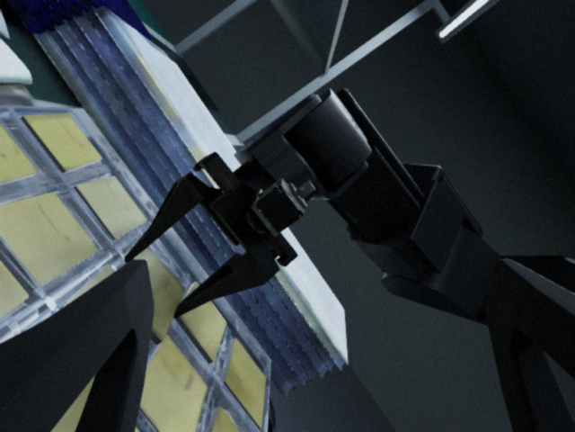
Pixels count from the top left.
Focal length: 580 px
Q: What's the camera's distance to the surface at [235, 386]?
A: Around 50.7 centimetres.
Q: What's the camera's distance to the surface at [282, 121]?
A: Around 44.5 centimetres.
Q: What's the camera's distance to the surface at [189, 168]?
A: Around 80.9 centimetres.
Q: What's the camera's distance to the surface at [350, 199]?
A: Around 55.8 centimetres.
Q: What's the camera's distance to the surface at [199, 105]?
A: Around 103.9 centimetres.
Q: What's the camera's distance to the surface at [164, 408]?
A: Around 37.1 centimetres.
